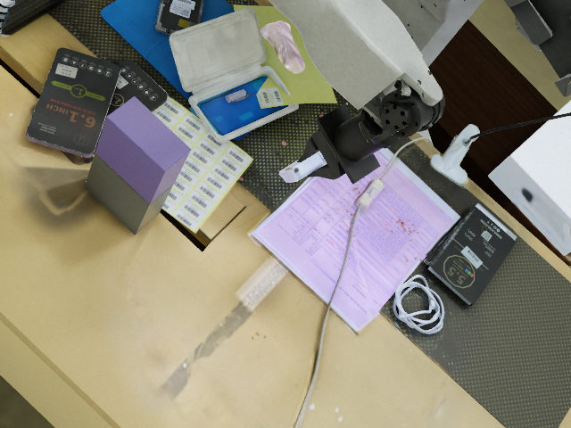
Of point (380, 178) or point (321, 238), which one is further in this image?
point (380, 178)

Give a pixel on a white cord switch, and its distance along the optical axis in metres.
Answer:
(364, 205), 1.323 metres

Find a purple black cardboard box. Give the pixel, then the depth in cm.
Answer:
(133, 133), 103.6 cm

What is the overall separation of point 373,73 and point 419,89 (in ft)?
0.200

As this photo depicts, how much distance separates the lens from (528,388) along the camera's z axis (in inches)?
50.98

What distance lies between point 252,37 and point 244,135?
0.558 ft

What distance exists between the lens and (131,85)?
127.9 centimetres

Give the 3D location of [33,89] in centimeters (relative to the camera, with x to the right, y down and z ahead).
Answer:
(-37.7, -18.6, 126.2)

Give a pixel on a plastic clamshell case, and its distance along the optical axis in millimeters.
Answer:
(214, 43), 1325 millimeters

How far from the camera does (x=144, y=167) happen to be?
3.451 feet

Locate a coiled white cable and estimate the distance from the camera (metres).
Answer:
(434, 304), 1.280 metres

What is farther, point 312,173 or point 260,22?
point 260,22

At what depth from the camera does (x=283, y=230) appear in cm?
126.6

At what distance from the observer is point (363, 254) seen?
129.6cm

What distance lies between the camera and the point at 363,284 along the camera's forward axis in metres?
1.272

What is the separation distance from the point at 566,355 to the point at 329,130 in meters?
0.550

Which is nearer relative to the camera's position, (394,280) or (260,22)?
(394,280)

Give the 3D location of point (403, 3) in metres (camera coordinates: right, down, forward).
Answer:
(0.187, -0.334, 1.335)

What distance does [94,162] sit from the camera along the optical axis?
1.125 meters

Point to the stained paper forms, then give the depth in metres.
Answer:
(380,225), 1.332 metres

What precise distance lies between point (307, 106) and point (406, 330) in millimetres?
403

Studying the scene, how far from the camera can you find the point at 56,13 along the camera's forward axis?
130.6 cm
